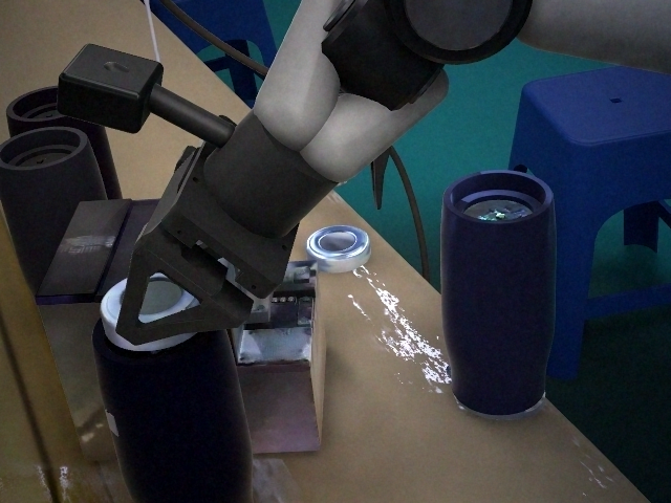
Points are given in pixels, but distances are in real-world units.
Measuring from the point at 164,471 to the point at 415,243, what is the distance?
1747 mm

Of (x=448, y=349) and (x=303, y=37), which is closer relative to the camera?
(x=303, y=37)

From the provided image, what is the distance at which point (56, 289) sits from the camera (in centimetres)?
66.1

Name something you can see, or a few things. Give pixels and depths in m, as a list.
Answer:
- silvery round disc [329,255]: 0.910 m
- dark blue round case [515,297]: 0.666 m

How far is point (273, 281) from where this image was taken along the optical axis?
491 millimetres

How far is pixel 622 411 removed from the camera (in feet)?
5.876

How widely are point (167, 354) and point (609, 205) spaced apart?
4.231 ft

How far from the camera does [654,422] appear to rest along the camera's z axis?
1760 millimetres

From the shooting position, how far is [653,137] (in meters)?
1.691

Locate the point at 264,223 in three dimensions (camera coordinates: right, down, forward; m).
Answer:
(-0.035, -0.014, 0.502)

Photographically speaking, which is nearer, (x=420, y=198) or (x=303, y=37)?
(x=303, y=37)

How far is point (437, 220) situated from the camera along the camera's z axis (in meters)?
2.381

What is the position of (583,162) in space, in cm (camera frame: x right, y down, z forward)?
(41.5, -14.8, 169.4)

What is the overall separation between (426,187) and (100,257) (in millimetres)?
1876

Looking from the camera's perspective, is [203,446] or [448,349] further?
[448,349]

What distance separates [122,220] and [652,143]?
3.916ft

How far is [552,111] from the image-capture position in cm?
178.6

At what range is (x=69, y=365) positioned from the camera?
0.687 meters
